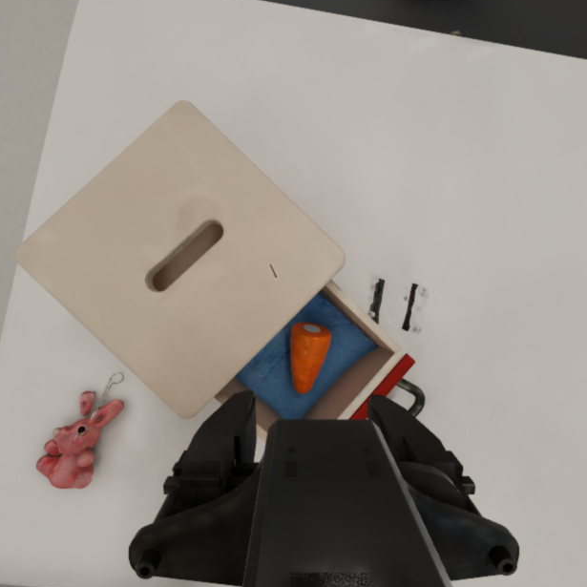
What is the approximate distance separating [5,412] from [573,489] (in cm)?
58.1

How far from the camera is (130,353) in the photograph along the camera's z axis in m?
0.183

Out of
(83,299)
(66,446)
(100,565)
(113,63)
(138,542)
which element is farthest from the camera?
(113,63)

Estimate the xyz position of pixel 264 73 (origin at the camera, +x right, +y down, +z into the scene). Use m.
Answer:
(-0.031, -0.236, 0.310)

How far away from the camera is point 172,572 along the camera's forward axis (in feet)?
0.254

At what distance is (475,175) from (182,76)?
0.332m

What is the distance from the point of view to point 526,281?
0.313 metres

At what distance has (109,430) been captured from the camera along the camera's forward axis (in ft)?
0.940

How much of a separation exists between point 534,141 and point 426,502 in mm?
408

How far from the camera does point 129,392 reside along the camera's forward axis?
289 millimetres

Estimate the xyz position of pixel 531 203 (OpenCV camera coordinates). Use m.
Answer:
(0.263, -0.099, 0.317)

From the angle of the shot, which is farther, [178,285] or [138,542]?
[178,285]

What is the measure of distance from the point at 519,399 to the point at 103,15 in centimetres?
59.8

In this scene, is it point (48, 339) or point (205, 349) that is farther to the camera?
point (48, 339)

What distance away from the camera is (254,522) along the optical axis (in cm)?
4.9

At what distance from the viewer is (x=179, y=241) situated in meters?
0.187

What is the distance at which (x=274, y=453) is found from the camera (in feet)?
0.203
